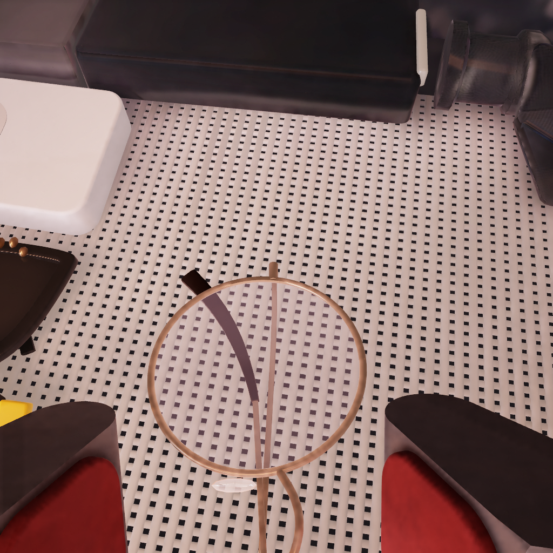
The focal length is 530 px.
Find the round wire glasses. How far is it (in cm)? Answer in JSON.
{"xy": [218, 369], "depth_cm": 12.0}
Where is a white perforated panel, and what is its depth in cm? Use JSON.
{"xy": [310, 522], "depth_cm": 16.5}
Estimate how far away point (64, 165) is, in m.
0.207
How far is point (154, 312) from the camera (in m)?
0.198
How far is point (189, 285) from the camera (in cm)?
14.4
